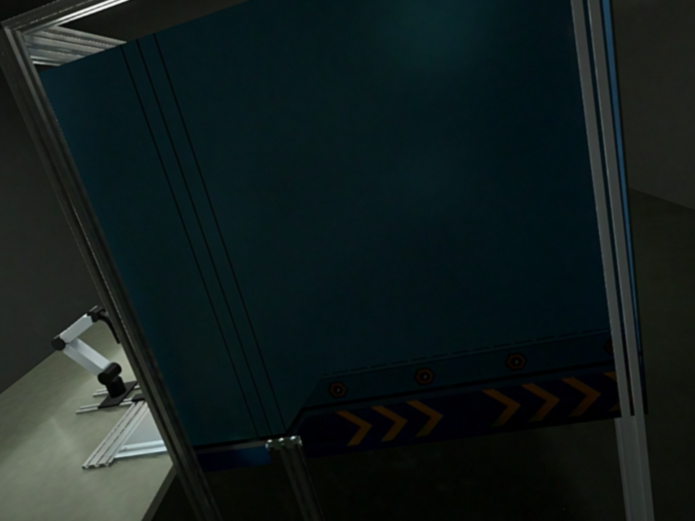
Query: Tell me the distance from the camera to point <420, 227>. [centimetres]
Result: approximately 89.0 cm
Query: I'm wondering how far point <332, 465> is from point <452, 450>. [centimetres]
Result: approximately 52.4 cm
Query: Where along the depth axis is point <452, 450>, counting from the camera in centimetres?
Result: approximately 194.1 cm
Query: Give me the range from the camera to point <509, 354>. [centimetres]
Result: approximately 96.8 cm
Query: Along the viewing direction, how far away is point <332, 465> in centimetres?
Result: approximately 202.1 cm
Query: From where this photo was taken, how far away is point <366, 312> in centimetres?
Result: approximately 95.9 cm
Query: What distance separates point <615, 101> from the camera in centimetres?
Result: approximately 79.4 cm
Query: Tell me the distance from the viewpoint to point <506, 517>. [centimetres]
Result: approximately 161.4 cm
